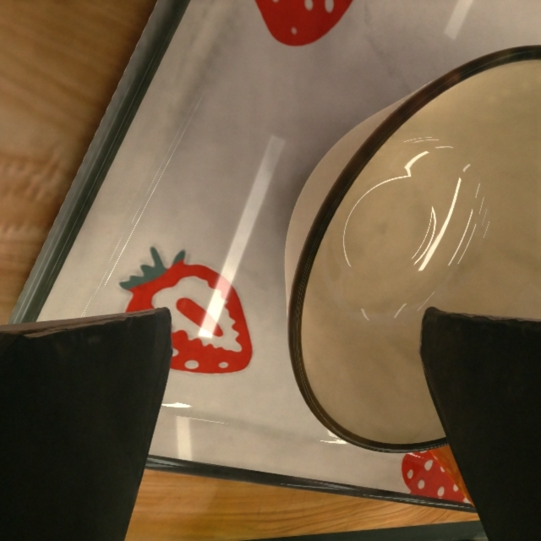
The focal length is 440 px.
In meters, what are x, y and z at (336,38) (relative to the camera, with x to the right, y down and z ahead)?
(0.023, -0.080, 0.152)

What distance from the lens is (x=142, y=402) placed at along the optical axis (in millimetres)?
89

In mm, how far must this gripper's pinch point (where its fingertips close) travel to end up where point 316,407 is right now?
37

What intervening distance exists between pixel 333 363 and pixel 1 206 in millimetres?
122

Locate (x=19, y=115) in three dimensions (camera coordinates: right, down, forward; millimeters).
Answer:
(-75, -47, 132)

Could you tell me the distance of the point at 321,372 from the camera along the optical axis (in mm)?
144

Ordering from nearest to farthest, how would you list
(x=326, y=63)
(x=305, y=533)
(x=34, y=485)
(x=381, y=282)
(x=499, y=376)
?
(x=34, y=485)
(x=499, y=376)
(x=326, y=63)
(x=381, y=282)
(x=305, y=533)

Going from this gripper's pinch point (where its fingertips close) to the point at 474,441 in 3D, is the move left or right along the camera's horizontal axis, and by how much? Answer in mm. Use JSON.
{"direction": "right", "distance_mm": 33}

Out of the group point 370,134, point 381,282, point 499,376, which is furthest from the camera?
point 381,282

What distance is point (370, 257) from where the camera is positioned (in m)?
0.183

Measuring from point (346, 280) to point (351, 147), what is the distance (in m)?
0.079

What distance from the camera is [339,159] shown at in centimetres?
11.5

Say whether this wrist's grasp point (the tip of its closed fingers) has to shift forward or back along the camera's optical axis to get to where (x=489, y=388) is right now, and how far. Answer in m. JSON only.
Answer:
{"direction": "back", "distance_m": 0.028}

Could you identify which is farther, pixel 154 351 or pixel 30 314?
pixel 30 314

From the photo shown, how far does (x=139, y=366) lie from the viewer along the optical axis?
0.282ft

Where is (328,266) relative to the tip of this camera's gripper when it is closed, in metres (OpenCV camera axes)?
(0.016, -0.009, 0.066)

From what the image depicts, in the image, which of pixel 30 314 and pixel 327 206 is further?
pixel 30 314

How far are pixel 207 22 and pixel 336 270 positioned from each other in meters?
0.098

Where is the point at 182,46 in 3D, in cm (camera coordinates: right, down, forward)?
(-2.6, -6.5, 12.8)

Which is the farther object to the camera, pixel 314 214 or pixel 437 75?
pixel 437 75

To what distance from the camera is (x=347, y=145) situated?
0.119 metres

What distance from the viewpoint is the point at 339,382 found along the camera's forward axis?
6.02 inches

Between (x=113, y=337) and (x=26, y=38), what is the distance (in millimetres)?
104

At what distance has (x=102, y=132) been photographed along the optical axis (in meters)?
0.125

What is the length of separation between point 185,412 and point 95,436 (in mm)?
133

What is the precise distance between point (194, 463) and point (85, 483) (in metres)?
0.138

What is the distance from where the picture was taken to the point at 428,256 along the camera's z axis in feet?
0.630
